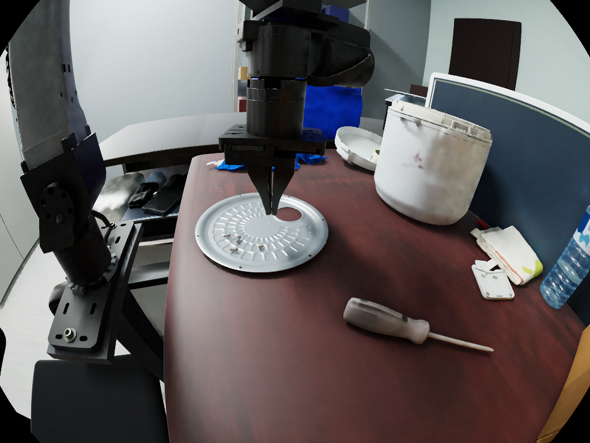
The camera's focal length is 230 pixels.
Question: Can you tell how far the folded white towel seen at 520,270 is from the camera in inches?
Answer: 9.7 in

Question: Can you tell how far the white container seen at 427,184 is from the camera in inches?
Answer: 12.8 in

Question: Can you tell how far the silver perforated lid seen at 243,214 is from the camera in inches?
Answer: 14.1 in

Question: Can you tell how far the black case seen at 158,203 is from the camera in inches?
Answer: 21.4 in

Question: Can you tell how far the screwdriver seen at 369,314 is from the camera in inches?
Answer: 7.6 in

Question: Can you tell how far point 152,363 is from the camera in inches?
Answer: 11.4 in

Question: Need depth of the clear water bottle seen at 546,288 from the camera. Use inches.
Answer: 8.3 in

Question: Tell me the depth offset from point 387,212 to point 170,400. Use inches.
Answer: -10.5 in

